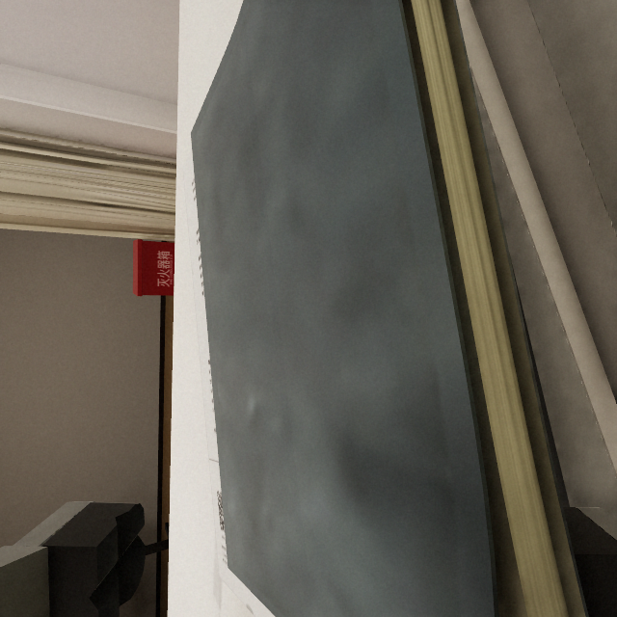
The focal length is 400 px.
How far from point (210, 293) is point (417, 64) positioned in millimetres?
132

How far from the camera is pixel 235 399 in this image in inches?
6.19

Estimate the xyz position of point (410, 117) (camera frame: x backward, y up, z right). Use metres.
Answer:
(-0.069, 0.033, 0.018)

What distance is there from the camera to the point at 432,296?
0.215ft

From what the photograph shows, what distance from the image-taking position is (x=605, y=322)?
103 millimetres

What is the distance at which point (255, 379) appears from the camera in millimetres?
139

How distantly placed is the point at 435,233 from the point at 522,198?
0.209 feet

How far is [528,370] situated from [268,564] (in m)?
0.114

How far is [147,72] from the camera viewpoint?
4.115 feet

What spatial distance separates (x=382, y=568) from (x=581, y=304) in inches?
3.33

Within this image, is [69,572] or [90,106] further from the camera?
[90,106]

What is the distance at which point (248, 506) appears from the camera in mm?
149

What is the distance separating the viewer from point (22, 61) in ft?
4.091

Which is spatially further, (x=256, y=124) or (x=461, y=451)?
(x=256, y=124)

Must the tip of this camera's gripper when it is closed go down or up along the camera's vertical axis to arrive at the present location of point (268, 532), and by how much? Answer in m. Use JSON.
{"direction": "down", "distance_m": 0.028}

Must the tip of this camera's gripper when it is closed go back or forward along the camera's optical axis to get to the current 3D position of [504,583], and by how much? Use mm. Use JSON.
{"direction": "back", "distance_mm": 24}

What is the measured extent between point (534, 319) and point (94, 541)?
11.1cm

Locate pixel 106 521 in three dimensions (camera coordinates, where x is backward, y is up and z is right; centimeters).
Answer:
(-7.4, -4.0, -3.8)

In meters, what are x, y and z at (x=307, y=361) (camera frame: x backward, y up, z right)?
(-0.107, -0.014, 0.000)

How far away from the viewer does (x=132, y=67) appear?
122.7 centimetres

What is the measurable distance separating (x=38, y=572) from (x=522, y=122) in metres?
0.159

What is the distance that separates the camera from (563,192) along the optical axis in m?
0.111

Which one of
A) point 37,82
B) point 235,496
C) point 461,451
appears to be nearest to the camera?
point 461,451

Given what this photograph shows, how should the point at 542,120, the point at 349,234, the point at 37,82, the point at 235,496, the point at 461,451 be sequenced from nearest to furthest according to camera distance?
the point at 461,451, the point at 349,234, the point at 542,120, the point at 235,496, the point at 37,82

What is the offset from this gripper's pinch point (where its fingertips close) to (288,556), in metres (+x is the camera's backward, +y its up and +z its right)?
(-0.037, -0.028, -0.010)

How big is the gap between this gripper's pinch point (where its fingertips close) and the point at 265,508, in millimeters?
58

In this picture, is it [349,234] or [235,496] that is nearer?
[349,234]
